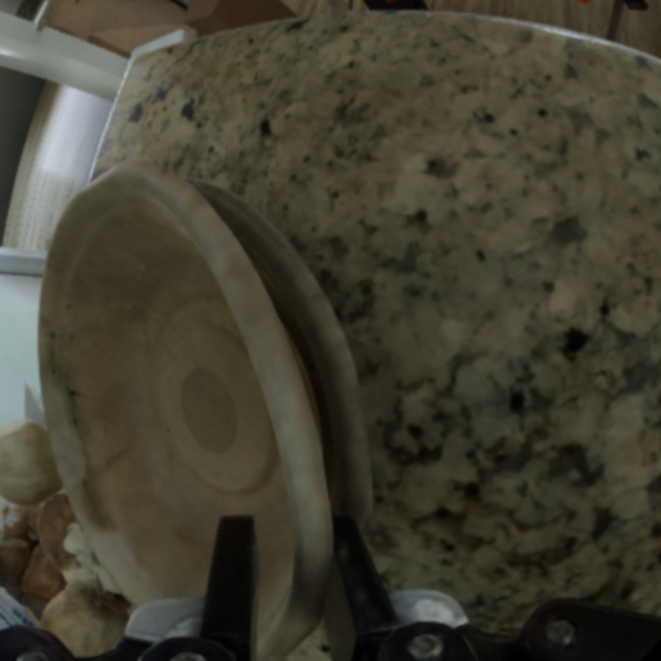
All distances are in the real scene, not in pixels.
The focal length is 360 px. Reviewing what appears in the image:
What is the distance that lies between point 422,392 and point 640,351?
0.084 metres

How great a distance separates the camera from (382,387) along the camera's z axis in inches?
5.55

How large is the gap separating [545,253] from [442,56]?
0.091 metres

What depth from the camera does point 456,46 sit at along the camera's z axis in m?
0.114

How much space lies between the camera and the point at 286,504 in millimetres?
140

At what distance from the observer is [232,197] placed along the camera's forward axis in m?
0.097

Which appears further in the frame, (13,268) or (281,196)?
(13,268)

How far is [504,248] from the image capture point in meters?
0.117

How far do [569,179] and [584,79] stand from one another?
0.044 metres

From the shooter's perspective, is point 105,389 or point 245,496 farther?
point 105,389

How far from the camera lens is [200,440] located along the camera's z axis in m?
0.168

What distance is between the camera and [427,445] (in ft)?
0.434

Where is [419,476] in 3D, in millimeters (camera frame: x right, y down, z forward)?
(36, 57, 134)

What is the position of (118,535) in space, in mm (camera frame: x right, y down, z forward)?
(-110, 119, 156)

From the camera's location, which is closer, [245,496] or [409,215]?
[409,215]

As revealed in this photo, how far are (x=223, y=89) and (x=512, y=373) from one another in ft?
0.696

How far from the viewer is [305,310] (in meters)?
0.087
